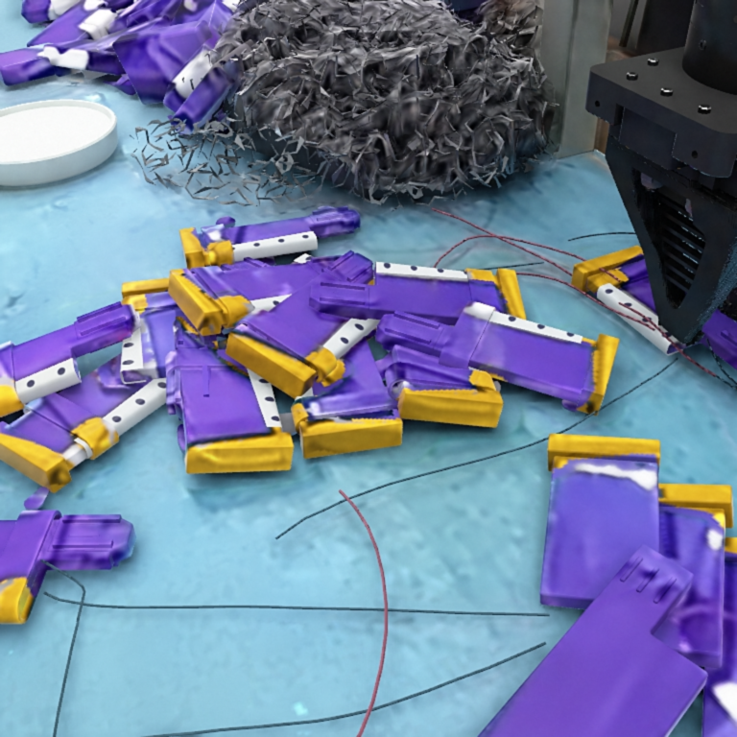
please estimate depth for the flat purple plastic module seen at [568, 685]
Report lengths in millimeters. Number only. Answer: 208
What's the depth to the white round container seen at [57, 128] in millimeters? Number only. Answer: 511
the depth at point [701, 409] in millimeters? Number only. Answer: 305
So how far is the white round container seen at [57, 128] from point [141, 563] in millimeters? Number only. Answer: 346
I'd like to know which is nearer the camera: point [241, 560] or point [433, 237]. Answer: point [241, 560]
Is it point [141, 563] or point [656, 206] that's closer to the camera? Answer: point [141, 563]
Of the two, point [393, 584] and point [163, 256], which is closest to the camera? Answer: point [393, 584]
